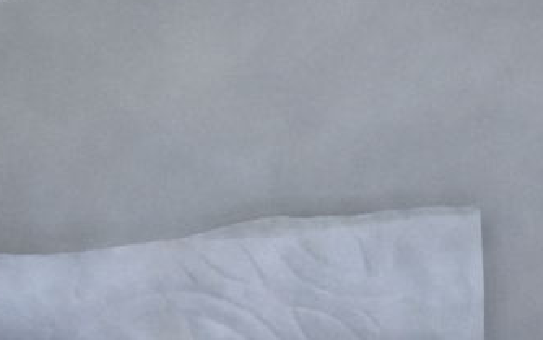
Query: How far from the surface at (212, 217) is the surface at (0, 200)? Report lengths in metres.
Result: They're about 0.052 metres apart.
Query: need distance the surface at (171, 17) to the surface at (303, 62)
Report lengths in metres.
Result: It's about 0.033 metres.
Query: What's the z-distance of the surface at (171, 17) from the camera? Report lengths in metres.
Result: The depth is 0.207 metres.
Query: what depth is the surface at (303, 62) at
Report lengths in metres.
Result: 0.213 metres, roughly.
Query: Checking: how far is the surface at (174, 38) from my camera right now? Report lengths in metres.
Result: About 0.209 metres from the camera.
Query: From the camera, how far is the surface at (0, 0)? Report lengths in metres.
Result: 0.204 metres, roughly.
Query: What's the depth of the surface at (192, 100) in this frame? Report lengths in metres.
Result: 0.214 metres, roughly.
